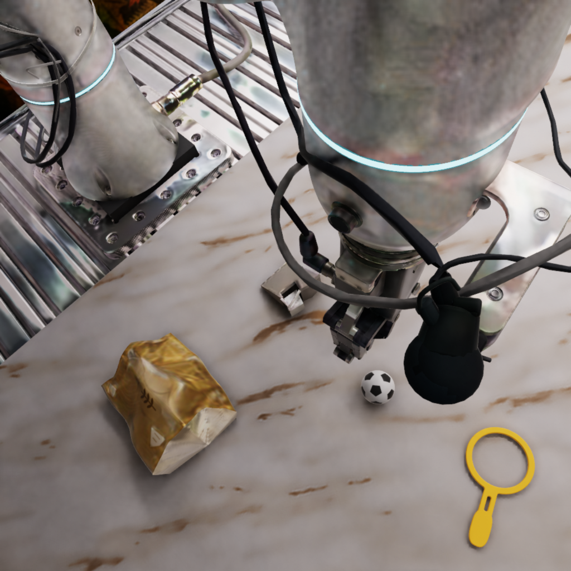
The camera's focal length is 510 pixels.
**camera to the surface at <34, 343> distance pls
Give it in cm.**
That's 64.1 cm.

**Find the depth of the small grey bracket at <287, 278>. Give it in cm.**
Maybe 60.1 cm.

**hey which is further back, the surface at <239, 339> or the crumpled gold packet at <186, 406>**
I think the surface at <239, 339>.

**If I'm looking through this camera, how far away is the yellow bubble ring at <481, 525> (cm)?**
I'd say 46.7 cm.

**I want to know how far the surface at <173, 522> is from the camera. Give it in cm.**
I'd estimate 51.8 cm.

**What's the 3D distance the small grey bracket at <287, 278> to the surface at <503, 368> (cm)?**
Close to 25.2 cm.

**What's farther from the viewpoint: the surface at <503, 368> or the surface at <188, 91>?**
It would be the surface at <188, 91>.

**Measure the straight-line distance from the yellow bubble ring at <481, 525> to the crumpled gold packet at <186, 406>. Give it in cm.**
Estimated: 29.7 cm.

